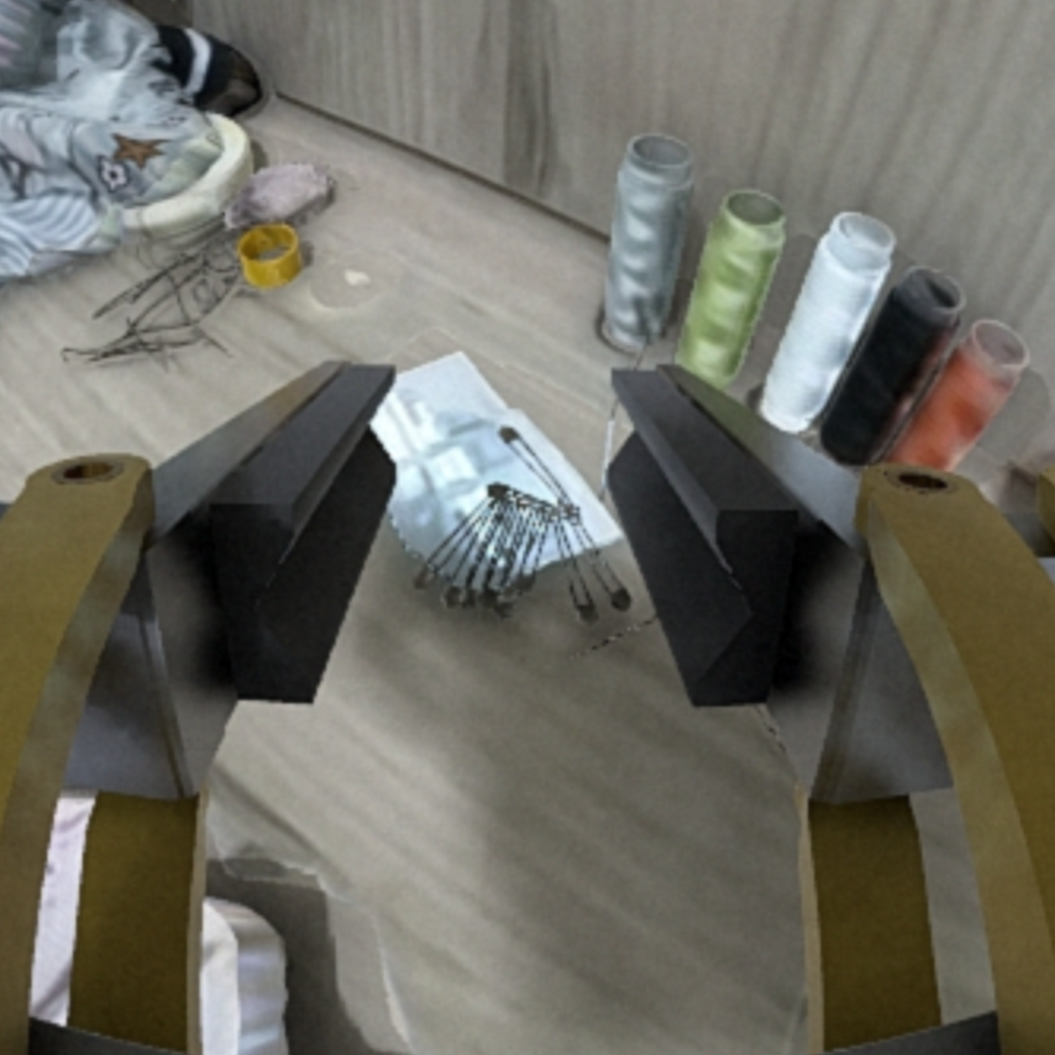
The estimated width of the grey spool at (657, 217) is 1.7cm.
Looking through the camera, the grey spool at (657, 217) is about 16.7cm away.
